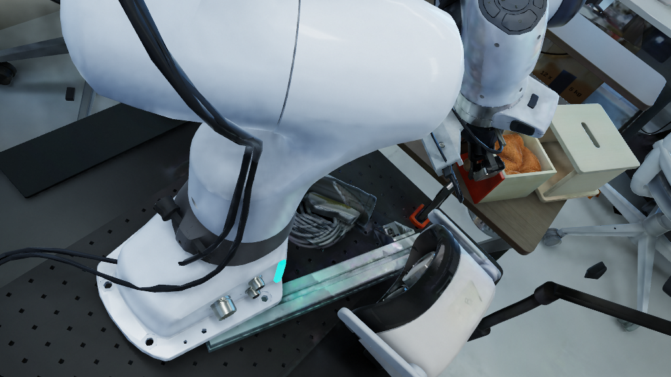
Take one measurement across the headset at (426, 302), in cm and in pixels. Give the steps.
True span ≈ 18.7 cm
Opposite edges: (375, 358), (477, 248)
Span in pixels = √((477 − 375)² + (358 − 248)²) = 150 px
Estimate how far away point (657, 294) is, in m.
1.773
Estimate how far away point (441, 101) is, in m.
0.294
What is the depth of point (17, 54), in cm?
140.8
